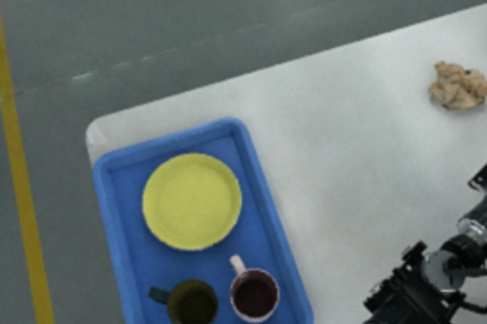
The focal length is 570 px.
width across the yellow-green plate @ (179, 194) = 0.184 metres
the pink mug @ (253, 305) width (real) = 0.079 metres
the crumpled brown paper @ (469, 92) width estimate = 0.100 metres
the crumpled brown paper @ (469, 92) camera depth = 1.114 metres
the yellow-green plate @ (179, 194) depth value = 1.073 metres
